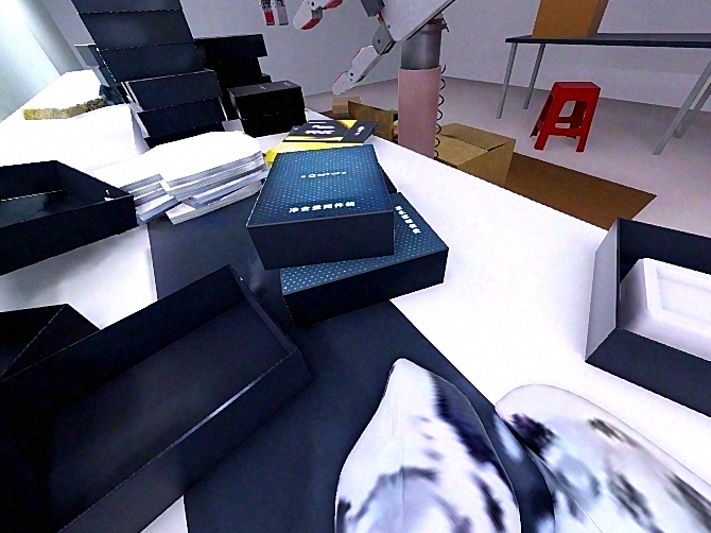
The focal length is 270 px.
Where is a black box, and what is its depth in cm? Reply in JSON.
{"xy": [331, 219], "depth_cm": 23.7}
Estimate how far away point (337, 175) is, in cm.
29.8
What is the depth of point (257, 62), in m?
0.850
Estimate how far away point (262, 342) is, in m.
0.264
